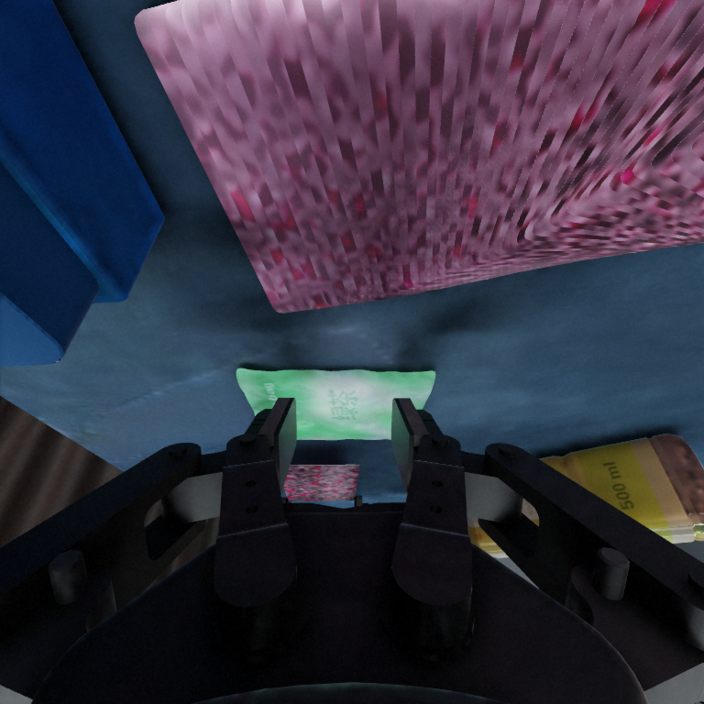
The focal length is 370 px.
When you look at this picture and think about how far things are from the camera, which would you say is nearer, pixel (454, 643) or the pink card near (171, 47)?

pixel (454, 643)

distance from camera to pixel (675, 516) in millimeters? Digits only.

213

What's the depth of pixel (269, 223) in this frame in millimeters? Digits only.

107

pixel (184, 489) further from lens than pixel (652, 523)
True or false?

False

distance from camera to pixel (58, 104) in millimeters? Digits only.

69

